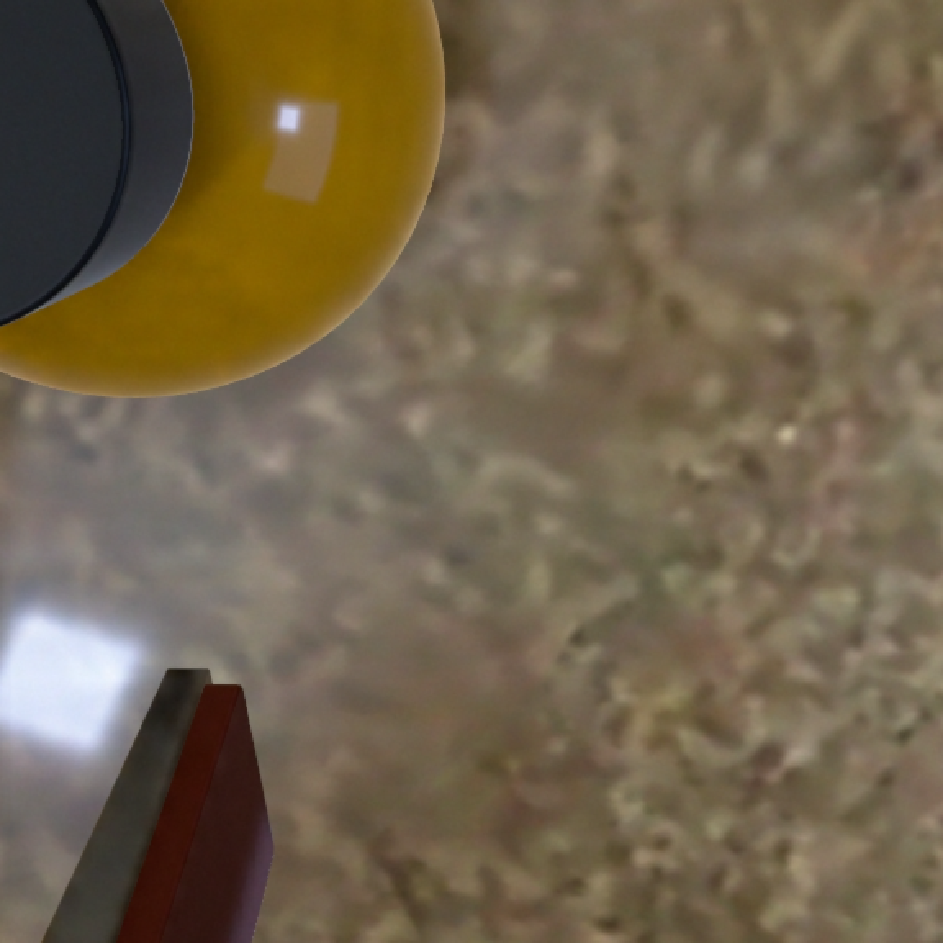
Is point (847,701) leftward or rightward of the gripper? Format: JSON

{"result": "right"}

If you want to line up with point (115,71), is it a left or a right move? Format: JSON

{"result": "left"}

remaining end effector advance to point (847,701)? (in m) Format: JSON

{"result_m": 0.096}

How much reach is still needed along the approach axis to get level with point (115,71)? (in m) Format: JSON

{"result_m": 0.031}

